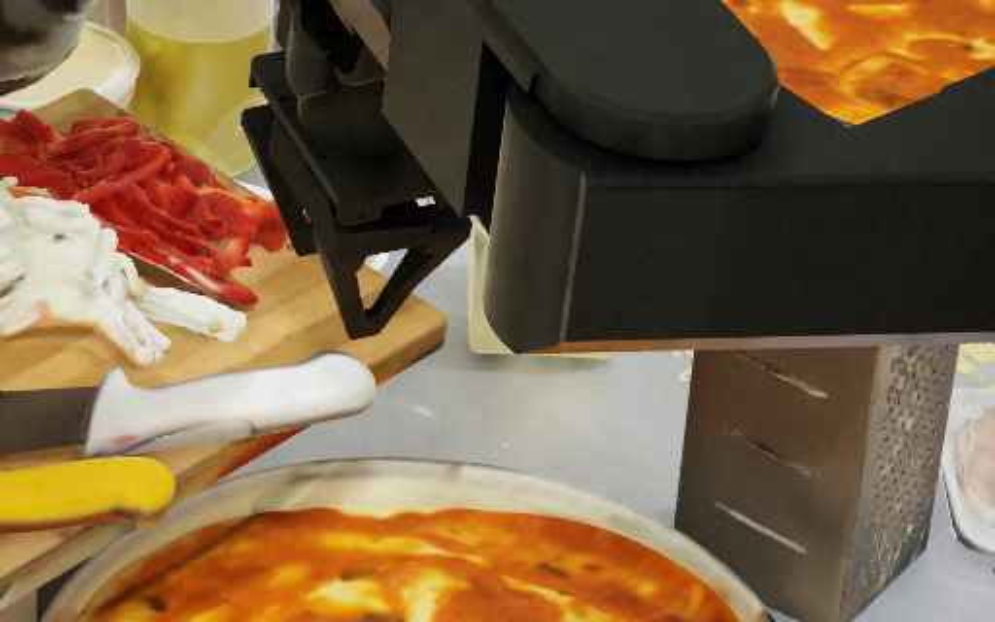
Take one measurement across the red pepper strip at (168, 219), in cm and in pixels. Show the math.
Physical span ~ 3.8 cm
Endpoints: (132, 200), (200, 236)
Span in the image = sqrt((200 - 132)**2 + (236 - 200)**2) = 77 px
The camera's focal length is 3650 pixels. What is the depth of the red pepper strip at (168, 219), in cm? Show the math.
Depth = focal length * physical span / span in the image = 3650 * 3.8 / 77 = 180.1 cm
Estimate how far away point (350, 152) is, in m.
1.531
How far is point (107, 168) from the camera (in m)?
1.752
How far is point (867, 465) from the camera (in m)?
1.701
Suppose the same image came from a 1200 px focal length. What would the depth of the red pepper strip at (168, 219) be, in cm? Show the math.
Depth = focal length * physical span / span in the image = 1200 * 3.8 / 77 = 59.2 cm
